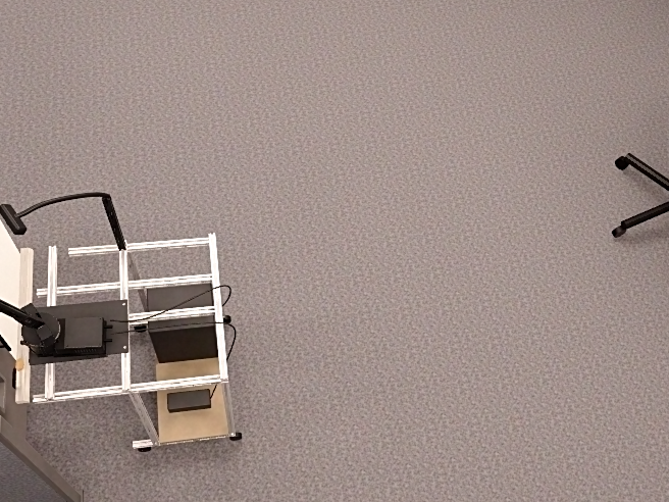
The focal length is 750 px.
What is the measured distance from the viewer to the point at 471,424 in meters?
2.633

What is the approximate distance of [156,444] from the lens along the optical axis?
2441 mm

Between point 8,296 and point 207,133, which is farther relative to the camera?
point 207,133

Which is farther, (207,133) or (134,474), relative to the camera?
(207,133)

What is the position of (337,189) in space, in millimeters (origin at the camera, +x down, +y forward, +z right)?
(-252, 3104, 12)

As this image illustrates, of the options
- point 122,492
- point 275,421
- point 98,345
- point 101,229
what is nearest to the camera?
point 98,345

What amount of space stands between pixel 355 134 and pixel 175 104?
2.535ft

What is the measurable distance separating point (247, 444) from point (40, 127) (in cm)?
158.8

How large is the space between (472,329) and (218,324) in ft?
3.667

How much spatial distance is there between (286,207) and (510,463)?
131.0 cm

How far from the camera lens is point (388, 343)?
2770 mm

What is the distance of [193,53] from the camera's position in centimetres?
341.3

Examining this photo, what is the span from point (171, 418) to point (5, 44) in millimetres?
1900

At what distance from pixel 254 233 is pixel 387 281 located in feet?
1.815

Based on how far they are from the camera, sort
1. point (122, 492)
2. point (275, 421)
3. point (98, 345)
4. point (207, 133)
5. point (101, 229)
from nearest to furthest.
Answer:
point (98, 345), point (122, 492), point (275, 421), point (101, 229), point (207, 133)

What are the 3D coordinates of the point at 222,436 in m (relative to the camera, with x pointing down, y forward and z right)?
(0.614, 2.471, -0.369)

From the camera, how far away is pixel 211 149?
3155 mm

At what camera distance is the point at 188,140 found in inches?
124.75

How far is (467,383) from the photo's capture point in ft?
8.901

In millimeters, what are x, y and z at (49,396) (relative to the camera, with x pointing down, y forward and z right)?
(380, 1968, -742)

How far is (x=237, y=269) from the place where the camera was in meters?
2.877

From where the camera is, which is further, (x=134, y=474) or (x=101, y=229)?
(x=101, y=229)

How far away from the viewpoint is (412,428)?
2.611 metres
